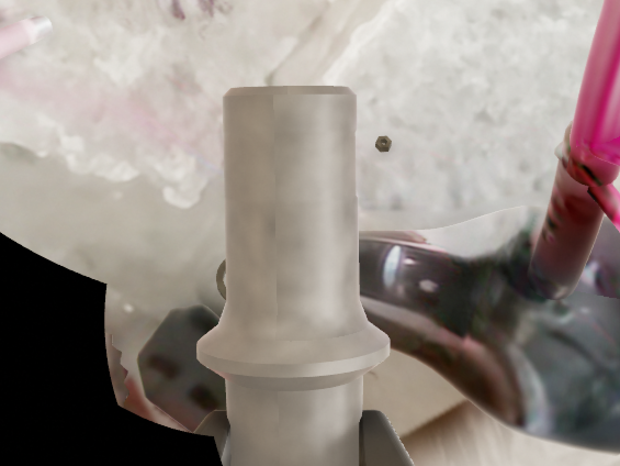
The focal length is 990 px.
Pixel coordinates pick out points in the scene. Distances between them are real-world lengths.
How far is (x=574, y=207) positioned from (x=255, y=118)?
385 mm

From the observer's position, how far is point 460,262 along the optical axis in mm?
583

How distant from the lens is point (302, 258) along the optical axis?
0.11 m

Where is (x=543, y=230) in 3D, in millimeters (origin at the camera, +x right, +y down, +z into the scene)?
(122, -2, 510)

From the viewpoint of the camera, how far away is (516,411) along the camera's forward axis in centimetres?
55.7

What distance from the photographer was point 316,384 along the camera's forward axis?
0.11 m

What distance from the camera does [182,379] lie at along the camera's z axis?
0.62 metres

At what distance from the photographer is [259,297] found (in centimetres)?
11.5

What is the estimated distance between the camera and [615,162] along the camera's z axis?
16.86 inches

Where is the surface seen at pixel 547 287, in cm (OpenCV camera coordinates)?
(13.0, 3.0, 53.9)

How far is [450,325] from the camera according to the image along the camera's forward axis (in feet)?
1.85

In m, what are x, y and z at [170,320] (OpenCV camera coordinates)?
(-0.091, 0.056, 0.652)

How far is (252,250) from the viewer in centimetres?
11.5
